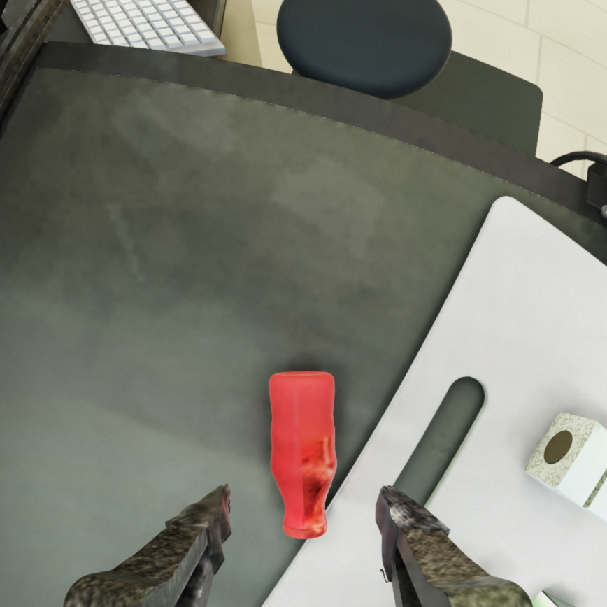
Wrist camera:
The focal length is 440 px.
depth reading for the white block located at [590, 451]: 16.2 cm
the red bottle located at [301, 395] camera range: 17.9 cm
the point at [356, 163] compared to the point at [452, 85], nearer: the point at [356, 163]
